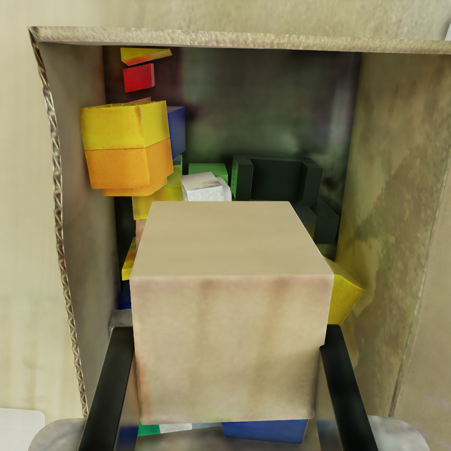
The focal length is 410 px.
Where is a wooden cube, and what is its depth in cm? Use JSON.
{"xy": [256, 325], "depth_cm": 10.0}
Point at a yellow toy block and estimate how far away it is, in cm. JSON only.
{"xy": [148, 54], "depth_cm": 22.0}
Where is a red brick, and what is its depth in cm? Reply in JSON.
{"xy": [139, 78], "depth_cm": 22.4}
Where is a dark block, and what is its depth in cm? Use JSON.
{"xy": [319, 223], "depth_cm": 24.0}
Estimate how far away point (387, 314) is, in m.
0.218
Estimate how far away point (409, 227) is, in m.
0.196
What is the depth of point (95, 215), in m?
0.221
